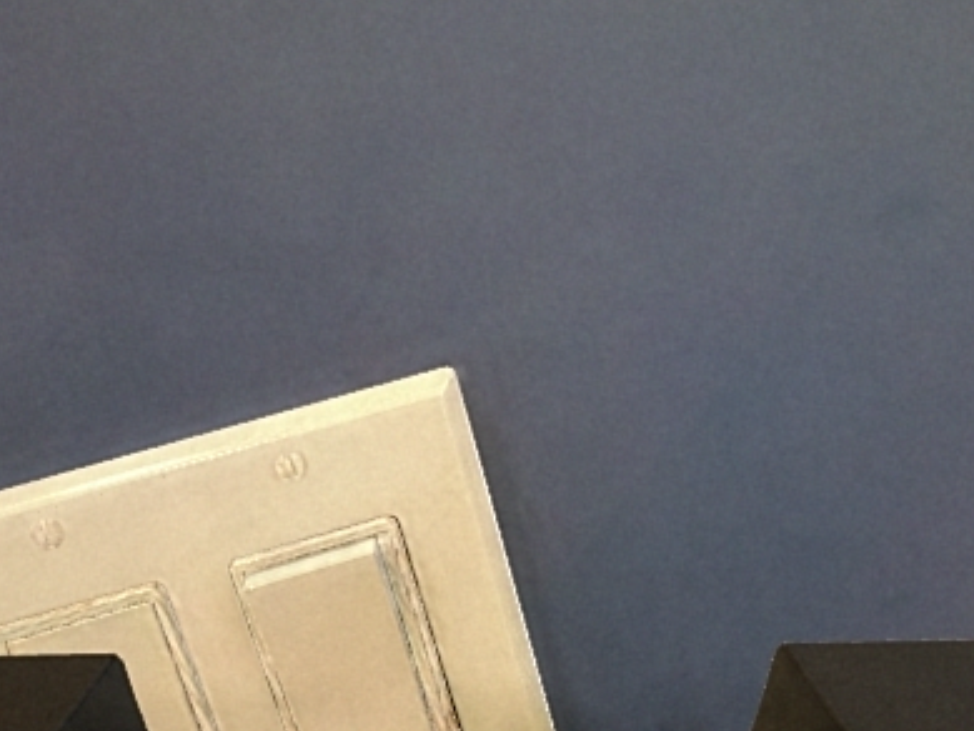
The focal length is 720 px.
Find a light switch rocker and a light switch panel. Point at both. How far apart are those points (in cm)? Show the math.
Light switch rocker: at (326, 644), depth ≈ 13.8 cm
Light switch panel: at (374, 469), depth ≈ 13.7 cm
Gap in the image plane ≈ 3.5 cm
Depth gap = 13.8 − 13.7 = 0.1 cm
Distance = √(gap in the image plane² + depth gap²) = √(3.5² + 0.1²) = 3.5 cm
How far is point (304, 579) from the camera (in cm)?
13.3
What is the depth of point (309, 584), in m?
0.134
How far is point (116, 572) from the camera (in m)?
0.136
